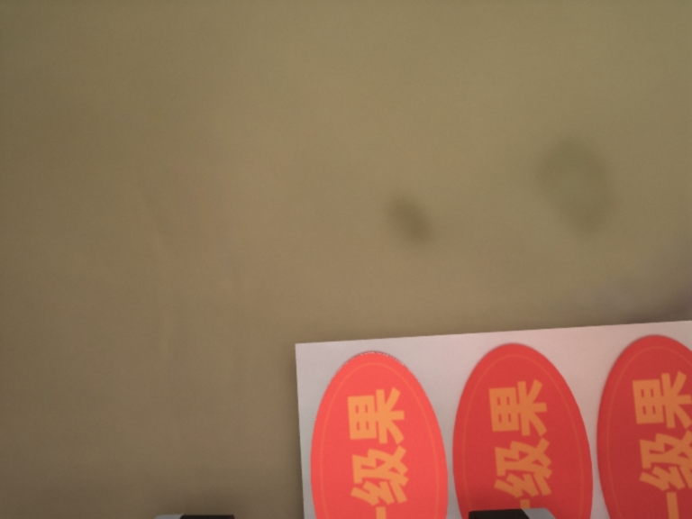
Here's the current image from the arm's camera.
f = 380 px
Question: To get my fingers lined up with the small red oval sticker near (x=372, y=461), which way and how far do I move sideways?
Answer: 5 mm to the right

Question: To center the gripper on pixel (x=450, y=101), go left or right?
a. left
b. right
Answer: b

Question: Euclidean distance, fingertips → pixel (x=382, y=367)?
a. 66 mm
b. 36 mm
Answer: b

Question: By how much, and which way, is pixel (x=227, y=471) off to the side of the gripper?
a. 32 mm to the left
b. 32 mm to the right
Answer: a

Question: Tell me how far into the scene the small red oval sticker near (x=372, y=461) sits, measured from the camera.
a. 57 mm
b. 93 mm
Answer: b

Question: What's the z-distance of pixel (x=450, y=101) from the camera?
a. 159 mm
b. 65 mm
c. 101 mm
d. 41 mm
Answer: c

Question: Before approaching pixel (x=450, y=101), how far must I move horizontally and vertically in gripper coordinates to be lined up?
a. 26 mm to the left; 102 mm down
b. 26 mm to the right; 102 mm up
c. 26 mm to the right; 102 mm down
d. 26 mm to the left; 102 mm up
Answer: b

